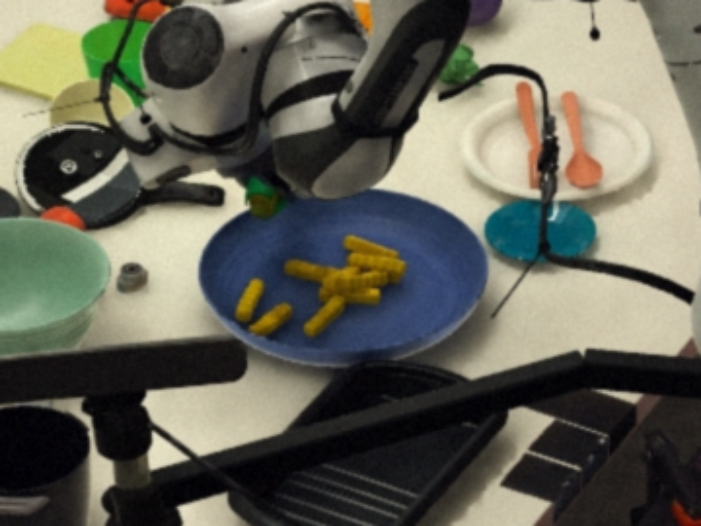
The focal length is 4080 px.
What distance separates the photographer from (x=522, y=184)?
12.068ft

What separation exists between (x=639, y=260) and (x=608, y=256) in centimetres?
2.8

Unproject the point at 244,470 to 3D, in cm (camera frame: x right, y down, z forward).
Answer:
(-7.0, 13.6, 268.0)

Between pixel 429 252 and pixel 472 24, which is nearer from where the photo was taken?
pixel 429 252

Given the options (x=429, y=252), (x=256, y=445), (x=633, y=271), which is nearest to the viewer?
(x=256, y=445)

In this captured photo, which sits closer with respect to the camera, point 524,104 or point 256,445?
point 256,445

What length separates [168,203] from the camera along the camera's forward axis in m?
3.67

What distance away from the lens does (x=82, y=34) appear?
3.91 metres

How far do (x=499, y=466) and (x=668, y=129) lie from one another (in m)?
0.53

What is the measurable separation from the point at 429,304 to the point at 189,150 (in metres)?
0.31

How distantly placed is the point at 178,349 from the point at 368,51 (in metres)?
0.58

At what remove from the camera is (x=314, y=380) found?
3.44 metres

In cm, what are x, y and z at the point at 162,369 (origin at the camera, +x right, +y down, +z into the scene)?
(-12.0, 6.8, 260.2)

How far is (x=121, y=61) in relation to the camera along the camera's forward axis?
379.1 centimetres

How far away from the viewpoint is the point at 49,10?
3.95 metres

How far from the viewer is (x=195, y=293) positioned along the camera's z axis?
3.55m

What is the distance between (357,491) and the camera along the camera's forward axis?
330.9 cm

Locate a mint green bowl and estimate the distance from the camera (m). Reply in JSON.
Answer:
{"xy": [41, 285], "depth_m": 3.504}
